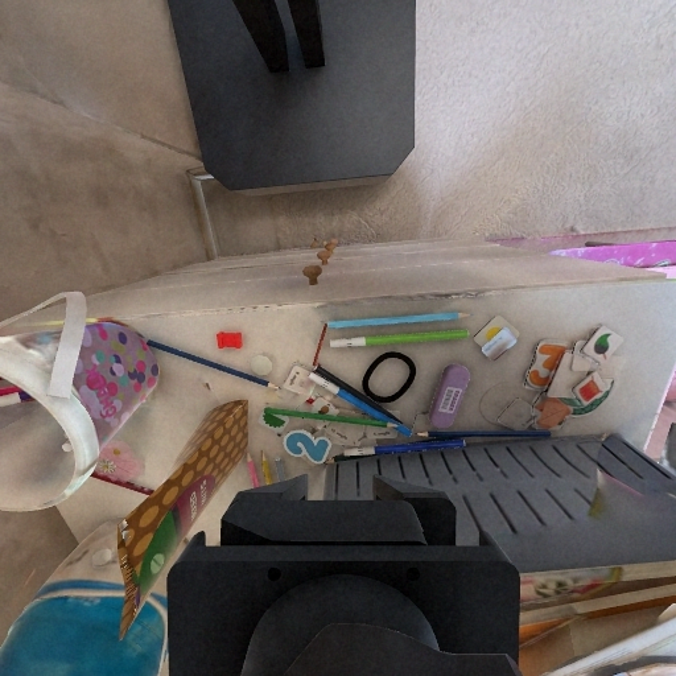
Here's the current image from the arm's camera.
How far ahead, along the approach direction, is the black ring seen at (404, 387) from the gripper fingers in inches? Round it. Digits only.
7
Quick check: fingertips to the nut bag seen at (186, 479), along the approach axis, how far in inches? Round it. Digits only.
3
Estimate how far the black ring seen at (404, 387) sits to the left or right of the gripper tips. (Unit: inches) Round it. Digits only. Use signs: + is right.
3
